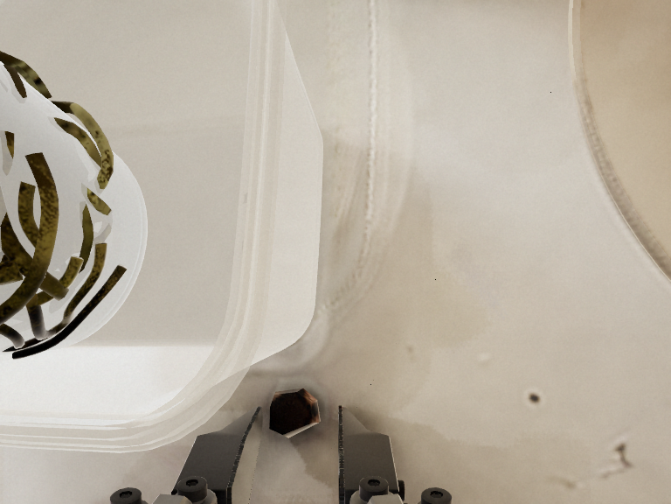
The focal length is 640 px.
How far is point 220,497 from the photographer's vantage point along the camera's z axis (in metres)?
0.141

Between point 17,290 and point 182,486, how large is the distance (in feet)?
0.241

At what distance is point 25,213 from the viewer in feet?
0.547

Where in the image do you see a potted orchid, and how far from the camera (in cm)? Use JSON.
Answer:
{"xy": [28, 297], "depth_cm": 17.0}

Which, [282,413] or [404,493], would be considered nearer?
[404,493]

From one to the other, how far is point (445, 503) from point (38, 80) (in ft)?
0.573

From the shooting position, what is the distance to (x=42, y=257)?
167 mm

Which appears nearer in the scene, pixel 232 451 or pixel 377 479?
pixel 377 479

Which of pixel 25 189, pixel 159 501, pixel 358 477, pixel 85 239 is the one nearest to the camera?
pixel 159 501

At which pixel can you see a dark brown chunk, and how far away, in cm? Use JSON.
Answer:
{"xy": [285, 414], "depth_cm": 19.9}

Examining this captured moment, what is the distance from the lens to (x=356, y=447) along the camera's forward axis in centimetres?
15.9

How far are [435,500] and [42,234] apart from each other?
117 mm

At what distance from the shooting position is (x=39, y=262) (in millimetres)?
167

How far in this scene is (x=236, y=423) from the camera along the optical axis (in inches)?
7.03

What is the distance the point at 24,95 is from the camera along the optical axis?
0.178m

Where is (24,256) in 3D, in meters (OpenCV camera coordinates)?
(-0.082, 0.001, 0.168)

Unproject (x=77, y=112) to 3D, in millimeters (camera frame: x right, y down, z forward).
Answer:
(-85, -46, 210)

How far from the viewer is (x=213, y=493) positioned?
0.137 m

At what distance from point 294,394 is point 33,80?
129mm
